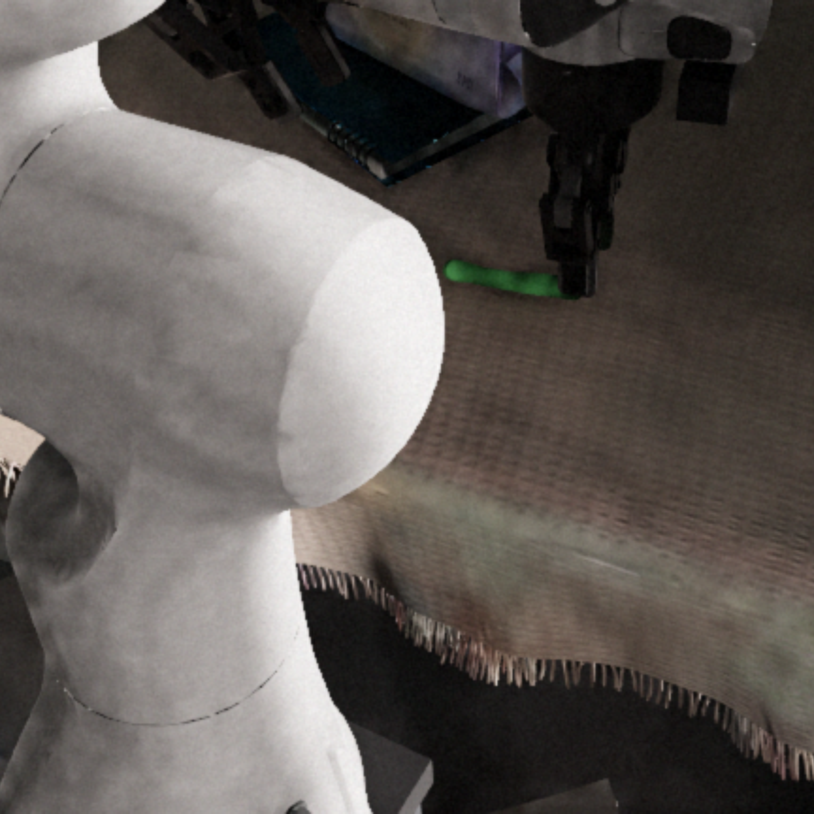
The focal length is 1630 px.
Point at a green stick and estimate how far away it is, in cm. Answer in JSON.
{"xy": [528, 285], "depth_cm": 100.6}
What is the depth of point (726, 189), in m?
1.06
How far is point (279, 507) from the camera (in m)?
0.51
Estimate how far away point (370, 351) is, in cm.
46.7
